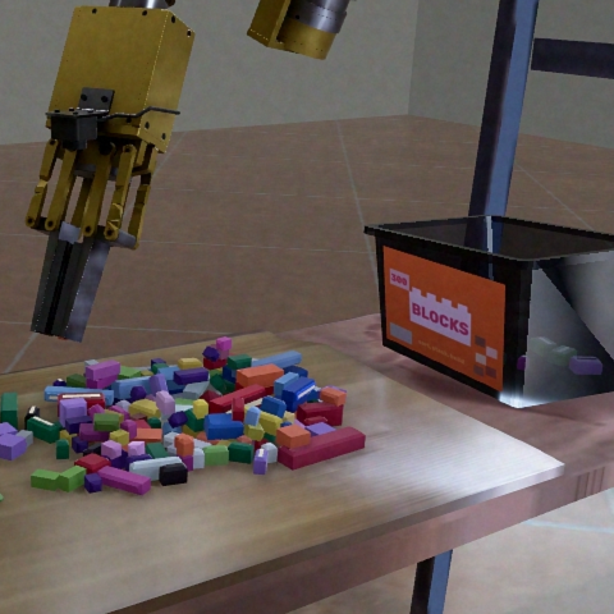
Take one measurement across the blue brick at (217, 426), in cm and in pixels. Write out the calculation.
Real span ≈ 2.7 cm
Endpoints: (203, 426), (244, 426)
Span in pixels = 244 - 203 = 41 px
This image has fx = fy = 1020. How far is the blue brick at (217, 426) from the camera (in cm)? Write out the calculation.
Distance = focal length * real span / span in pixels = 1020 * 2.7 / 41 = 67.2 cm
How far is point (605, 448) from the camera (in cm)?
75.6
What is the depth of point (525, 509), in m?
0.680
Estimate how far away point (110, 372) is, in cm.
74.6
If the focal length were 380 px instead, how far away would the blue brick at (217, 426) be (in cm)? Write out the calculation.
Distance = focal length * real span / span in pixels = 380 * 2.7 / 41 = 25.0 cm
